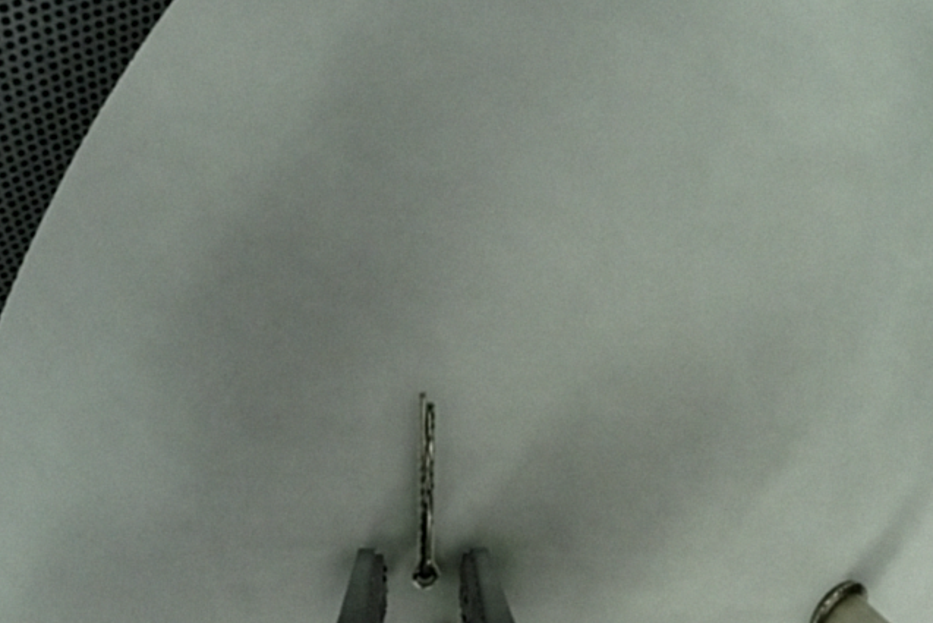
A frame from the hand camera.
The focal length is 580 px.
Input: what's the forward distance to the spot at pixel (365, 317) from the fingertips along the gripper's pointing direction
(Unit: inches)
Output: 0.3 inches
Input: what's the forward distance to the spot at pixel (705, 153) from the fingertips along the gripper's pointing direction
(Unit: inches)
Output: 0.4 inches
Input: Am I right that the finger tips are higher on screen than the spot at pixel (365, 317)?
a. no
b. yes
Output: a
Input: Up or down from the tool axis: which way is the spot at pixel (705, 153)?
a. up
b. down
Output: a
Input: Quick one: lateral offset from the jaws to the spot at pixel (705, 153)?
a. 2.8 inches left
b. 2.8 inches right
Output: b
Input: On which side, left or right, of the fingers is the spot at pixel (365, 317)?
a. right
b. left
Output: b
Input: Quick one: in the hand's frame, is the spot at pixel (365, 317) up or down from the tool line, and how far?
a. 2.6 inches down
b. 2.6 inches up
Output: b
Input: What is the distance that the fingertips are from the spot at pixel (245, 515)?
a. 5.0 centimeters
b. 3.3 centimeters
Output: a
